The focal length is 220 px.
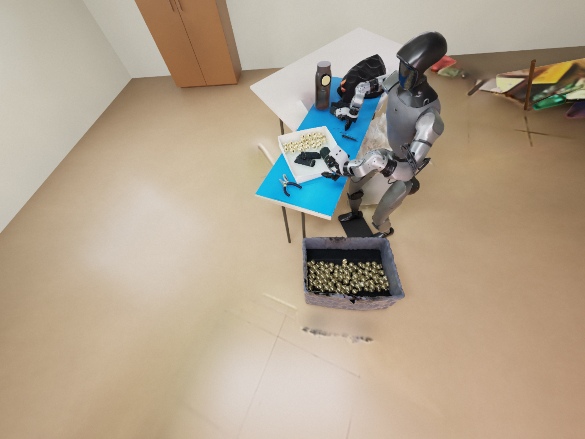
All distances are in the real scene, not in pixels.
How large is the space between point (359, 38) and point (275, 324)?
2.552m

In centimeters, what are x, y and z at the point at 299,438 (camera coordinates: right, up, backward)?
(3.6, -112.9, -112.8)

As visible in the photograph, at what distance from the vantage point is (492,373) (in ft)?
3.979

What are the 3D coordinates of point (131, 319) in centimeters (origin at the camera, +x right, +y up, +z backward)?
(-111.2, -68.9, -151.1)

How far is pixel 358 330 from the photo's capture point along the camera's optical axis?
1.374 m

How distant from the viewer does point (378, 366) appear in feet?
4.160

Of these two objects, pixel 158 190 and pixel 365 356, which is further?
pixel 158 190

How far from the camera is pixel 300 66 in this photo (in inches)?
71.77

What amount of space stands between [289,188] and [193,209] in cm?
127.7

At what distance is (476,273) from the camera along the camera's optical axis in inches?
59.45

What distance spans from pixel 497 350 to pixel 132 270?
2.508 m

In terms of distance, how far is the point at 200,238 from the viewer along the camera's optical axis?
5.994 ft

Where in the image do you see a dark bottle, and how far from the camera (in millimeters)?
(323,73), 1241 millimeters

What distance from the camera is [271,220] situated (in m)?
1.872

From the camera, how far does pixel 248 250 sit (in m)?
1.733

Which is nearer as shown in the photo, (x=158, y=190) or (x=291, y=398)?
(x=291, y=398)

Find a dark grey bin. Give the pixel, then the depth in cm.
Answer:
(331, 243), 143.4 cm

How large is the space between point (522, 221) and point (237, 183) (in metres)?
2.386

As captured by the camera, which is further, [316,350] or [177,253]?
[177,253]
